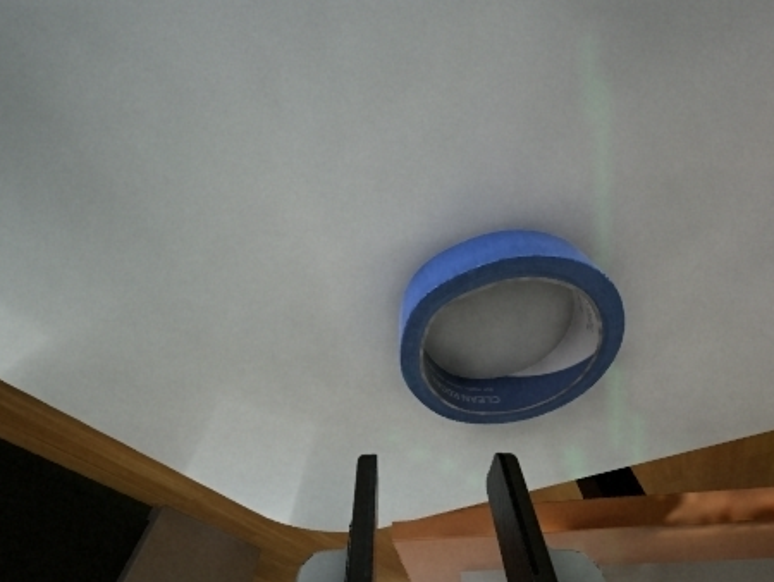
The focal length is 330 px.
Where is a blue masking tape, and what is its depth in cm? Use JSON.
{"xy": [558, 386], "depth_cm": 16.2}
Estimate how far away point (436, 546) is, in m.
0.301
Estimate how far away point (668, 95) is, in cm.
10.7
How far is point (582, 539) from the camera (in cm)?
28.8
